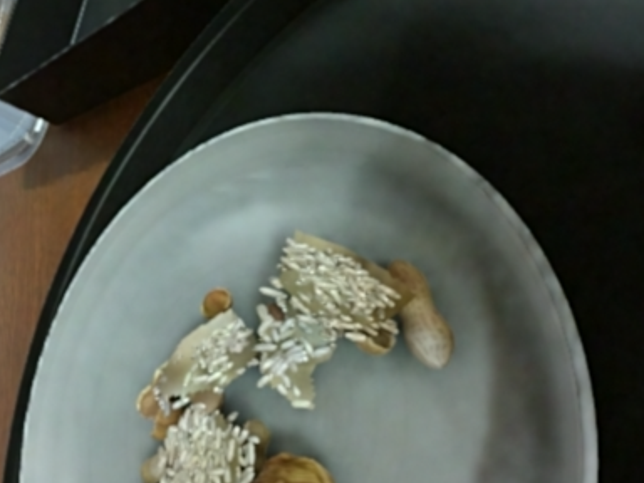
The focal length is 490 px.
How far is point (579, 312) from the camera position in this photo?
0.399 ft

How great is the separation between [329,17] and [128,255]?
122 millimetres

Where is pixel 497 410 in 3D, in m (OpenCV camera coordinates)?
(0.038, 0.039, 0.117)

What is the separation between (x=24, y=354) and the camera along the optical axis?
23.4cm

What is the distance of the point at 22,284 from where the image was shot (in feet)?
0.86

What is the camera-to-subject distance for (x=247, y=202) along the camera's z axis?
18.2 cm

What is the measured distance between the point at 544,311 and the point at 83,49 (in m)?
0.23

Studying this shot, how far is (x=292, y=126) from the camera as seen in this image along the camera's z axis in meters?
0.16

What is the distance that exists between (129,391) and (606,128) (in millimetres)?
167

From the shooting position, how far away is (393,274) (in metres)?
0.14

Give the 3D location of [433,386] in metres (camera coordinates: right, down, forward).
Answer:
(0.026, 0.037, 0.125)

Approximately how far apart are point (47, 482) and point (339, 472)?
11.9cm

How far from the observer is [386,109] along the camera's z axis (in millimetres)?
172

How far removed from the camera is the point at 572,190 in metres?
0.13
